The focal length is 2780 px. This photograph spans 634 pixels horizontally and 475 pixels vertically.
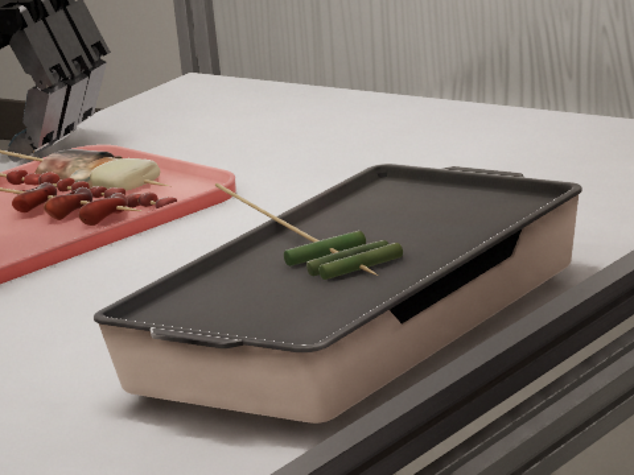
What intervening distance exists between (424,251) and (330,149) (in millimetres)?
489

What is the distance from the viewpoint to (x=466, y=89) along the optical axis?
264.1 centimetres

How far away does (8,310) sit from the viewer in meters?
2.12

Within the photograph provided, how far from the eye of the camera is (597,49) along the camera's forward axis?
100.01 inches

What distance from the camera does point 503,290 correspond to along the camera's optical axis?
1.98 meters

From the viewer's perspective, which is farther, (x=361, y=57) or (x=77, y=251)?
(x=361, y=57)

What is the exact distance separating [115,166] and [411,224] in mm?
427

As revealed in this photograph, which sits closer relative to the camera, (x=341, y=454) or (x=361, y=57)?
(x=341, y=454)

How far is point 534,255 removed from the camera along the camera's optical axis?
78.91 inches

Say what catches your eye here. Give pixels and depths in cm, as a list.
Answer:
- green bean skewer (346, 255): 194.8 cm
- dark red skewer (64, 206): 230.5 cm
- black griddle (248, 306): 189.3 cm

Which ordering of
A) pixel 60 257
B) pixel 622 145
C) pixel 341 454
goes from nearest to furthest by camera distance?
pixel 341 454, pixel 60 257, pixel 622 145

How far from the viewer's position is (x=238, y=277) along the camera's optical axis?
195.3cm

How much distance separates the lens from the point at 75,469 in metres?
1.81

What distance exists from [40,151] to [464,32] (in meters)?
0.42

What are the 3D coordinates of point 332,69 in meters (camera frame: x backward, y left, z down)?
(-2.729, -0.015, -0.165)

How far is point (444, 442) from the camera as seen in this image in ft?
12.17

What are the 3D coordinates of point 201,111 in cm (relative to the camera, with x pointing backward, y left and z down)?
(-260.8, 10.8, -11.8)

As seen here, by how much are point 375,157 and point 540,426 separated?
0.51m
